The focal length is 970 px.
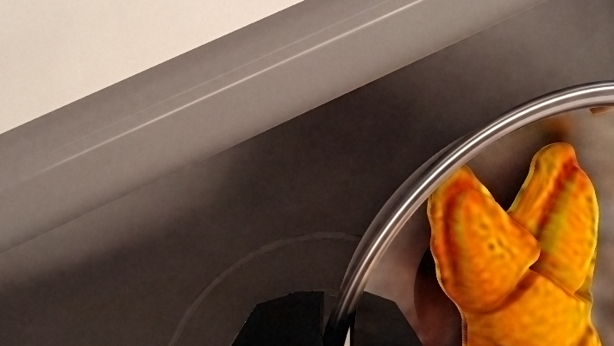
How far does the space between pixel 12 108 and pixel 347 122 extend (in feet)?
0.294

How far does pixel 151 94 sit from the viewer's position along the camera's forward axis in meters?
0.120

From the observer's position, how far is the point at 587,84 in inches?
6.03

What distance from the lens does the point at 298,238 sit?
201 millimetres

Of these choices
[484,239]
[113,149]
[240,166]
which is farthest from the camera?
[240,166]

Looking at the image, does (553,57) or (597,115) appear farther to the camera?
(553,57)

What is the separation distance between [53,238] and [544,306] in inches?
3.59

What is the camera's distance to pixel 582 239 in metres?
0.174

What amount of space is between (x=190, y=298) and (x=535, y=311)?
70mm

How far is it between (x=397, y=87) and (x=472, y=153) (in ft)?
0.167

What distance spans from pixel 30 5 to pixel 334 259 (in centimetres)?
10.4

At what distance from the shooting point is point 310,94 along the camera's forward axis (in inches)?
4.96

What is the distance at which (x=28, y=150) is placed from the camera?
117 mm

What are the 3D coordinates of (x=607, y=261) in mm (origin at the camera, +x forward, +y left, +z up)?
(200, -63, -18)

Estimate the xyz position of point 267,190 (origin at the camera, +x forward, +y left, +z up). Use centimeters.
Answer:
(19.6, 0.8, -0.3)

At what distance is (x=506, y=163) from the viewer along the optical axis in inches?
7.28

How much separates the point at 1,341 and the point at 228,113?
0.089m

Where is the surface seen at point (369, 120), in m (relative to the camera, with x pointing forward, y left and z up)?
(0.199, -0.013, 0.011)

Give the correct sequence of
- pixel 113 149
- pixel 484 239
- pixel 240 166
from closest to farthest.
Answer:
pixel 113 149, pixel 484 239, pixel 240 166

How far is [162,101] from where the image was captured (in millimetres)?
120

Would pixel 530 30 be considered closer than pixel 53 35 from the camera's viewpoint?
No

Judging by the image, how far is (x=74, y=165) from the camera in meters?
0.118
